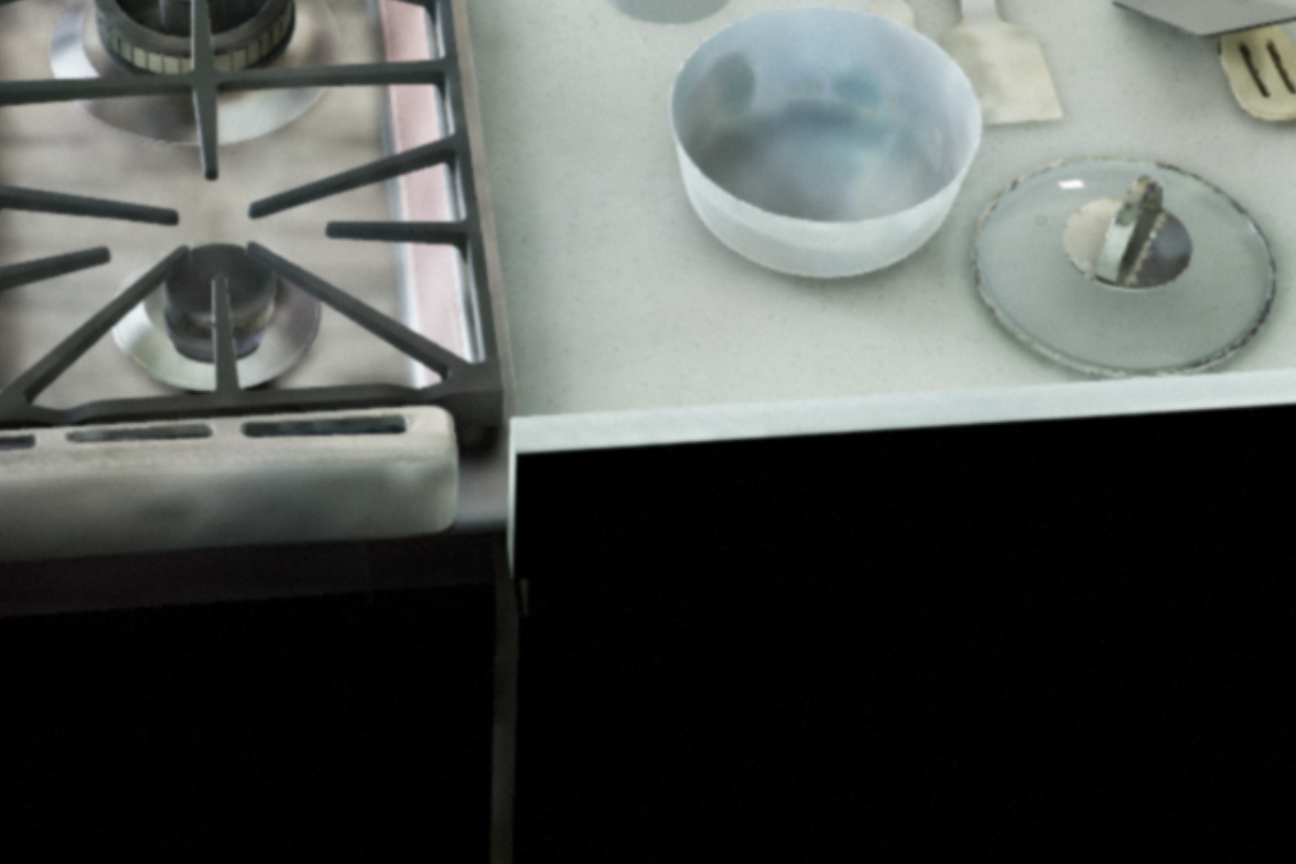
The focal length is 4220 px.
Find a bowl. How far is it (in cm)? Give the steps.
Pixel: (893, 132)
Edge pixels: (674, 140), (980, 140)
Size in the image = 980 - 674 = 306 px
Real size ≈ 17.5 cm
Distance = focal length × real size / size in the image = 4220 × 17.5 / 306 = 241.3 cm
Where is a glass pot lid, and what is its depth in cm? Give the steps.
Pixel: (1157, 252)
Edge pixels: (973, 236), (1273, 296)
Size in the image = √((1273 - 973)² + (296 - 236)²) = 306 px
Real size ≈ 17.4 cm
Distance = focal length × real size / size in the image = 4220 × 17.4 / 306 = 240.0 cm
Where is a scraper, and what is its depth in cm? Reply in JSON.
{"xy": [985, 49], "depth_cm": 252.4}
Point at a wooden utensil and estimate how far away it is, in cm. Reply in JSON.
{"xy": [1246, 91], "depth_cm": 251.4}
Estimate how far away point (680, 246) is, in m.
2.395
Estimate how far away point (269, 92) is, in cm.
247.8
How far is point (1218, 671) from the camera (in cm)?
238.9
